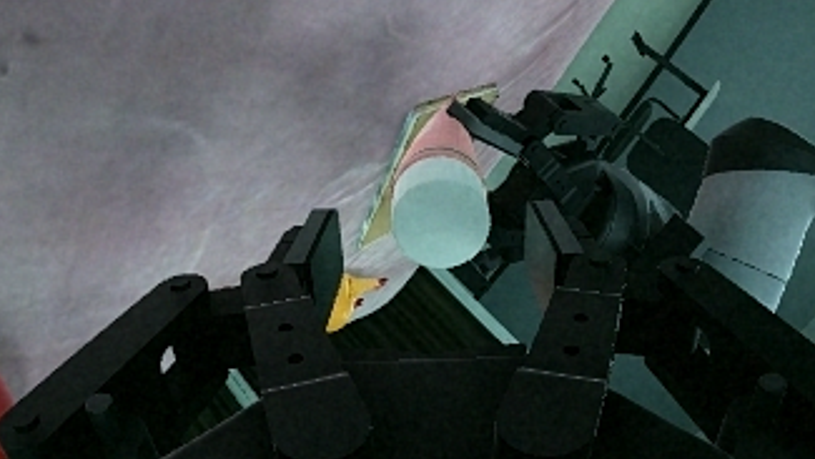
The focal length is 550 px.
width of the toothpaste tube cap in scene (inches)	1.2
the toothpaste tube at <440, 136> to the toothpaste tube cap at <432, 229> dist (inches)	1.9
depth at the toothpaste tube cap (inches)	6.7
